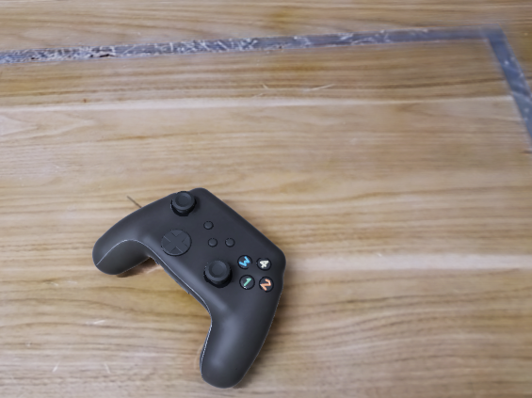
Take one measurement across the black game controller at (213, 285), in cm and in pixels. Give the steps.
Physical size ≈ 13.8 cm
Opposite edges: (140, 208), (265, 339)
Apparent size = sqrt((265 - 140)^2 + (339 - 208)^2) = 181 px
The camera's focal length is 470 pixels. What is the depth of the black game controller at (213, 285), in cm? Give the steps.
Distance = focal length * physical size / apparent size = 470 * 13.8 / 181 = 35.8 cm
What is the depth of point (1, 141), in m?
0.476
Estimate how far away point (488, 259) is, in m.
0.389
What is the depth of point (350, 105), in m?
0.477
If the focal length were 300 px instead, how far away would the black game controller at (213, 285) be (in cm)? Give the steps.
Distance = focal length * physical size / apparent size = 300 * 13.8 / 181 = 22.9 cm
